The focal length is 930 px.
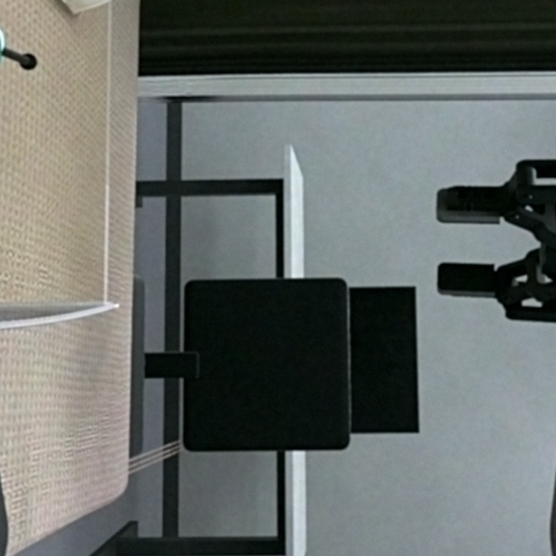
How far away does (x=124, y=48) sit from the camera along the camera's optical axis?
3.280 feet

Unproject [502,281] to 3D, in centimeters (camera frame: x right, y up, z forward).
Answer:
(14.6, -0.2, 60.0)

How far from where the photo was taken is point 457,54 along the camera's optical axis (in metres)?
1.156

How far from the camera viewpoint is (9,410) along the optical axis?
676mm

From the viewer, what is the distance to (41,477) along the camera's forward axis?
74.5cm

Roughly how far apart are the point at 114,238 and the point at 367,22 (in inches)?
16.50

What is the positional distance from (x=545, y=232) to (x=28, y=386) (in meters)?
0.402

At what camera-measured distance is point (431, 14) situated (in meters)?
1.107

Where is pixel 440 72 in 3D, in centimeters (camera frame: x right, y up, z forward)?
(22.5, 28.5, 125.6)

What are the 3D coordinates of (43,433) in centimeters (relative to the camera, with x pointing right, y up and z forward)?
(-18.3, -12.1, 75.0)

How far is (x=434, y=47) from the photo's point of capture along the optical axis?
1146 millimetres

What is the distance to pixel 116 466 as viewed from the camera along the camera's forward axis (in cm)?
97.6

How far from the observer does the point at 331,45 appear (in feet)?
3.776

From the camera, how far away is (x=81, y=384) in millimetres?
849
